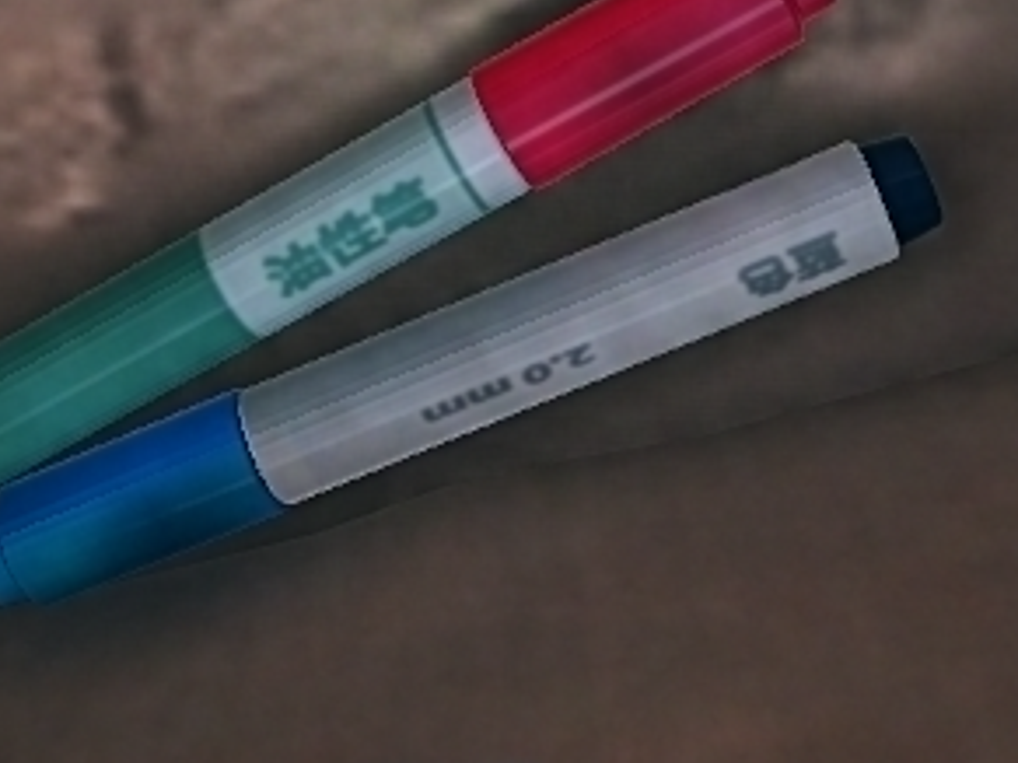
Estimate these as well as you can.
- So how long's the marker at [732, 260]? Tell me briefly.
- I'd say 9.6 centimeters.
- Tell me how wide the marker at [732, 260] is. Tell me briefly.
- Close to 1.7 centimeters.
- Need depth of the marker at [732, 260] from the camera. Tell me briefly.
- The marker at [732, 260] sits about 27.4 centimeters away.
